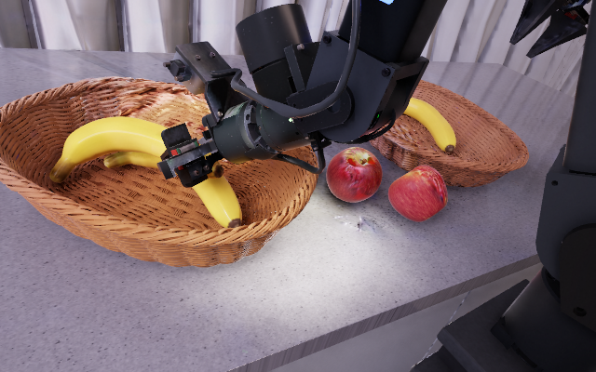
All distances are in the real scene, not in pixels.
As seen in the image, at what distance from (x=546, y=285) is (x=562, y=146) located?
0.090 metres

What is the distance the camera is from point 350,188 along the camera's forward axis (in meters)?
0.500

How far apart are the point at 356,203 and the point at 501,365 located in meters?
0.306

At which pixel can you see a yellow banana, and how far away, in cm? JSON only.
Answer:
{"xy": [447, 138], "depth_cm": 69.1}

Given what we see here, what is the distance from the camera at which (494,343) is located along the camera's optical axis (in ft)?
0.881

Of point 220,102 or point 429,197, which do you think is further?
point 429,197

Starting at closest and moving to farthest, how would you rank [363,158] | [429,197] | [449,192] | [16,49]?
1. [429,197]
2. [363,158]
3. [449,192]
4. [16,49]

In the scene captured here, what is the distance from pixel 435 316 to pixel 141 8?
32.78 inches

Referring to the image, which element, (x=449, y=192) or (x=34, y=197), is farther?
(x=449, y=192)

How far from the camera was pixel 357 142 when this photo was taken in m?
0.318

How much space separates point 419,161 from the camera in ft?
1.915

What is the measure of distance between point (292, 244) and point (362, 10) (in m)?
0.277

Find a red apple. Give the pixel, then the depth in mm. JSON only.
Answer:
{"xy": [418, 199], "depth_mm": 487}

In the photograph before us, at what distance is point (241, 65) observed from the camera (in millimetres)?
904

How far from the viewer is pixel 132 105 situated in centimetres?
55.1

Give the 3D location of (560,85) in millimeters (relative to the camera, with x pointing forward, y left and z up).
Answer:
(1790, -1236, 476)

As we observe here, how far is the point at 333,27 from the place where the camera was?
1051 mm

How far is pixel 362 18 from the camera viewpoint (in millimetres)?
248

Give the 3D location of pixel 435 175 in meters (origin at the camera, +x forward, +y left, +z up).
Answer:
(0.495, -0.179, 0.014)
